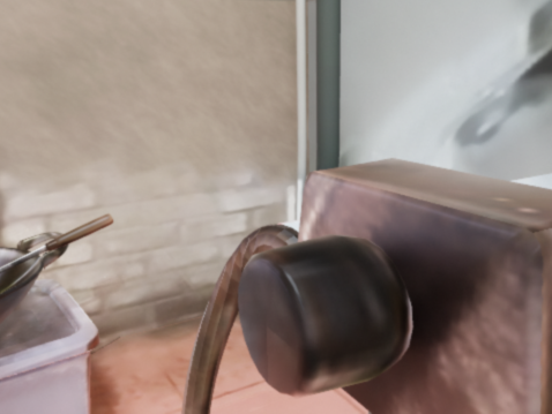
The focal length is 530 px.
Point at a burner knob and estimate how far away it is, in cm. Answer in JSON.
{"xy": [316, 296], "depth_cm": 11.7}
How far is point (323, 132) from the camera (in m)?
1.438
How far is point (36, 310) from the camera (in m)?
1.033
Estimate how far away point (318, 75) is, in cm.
141.5
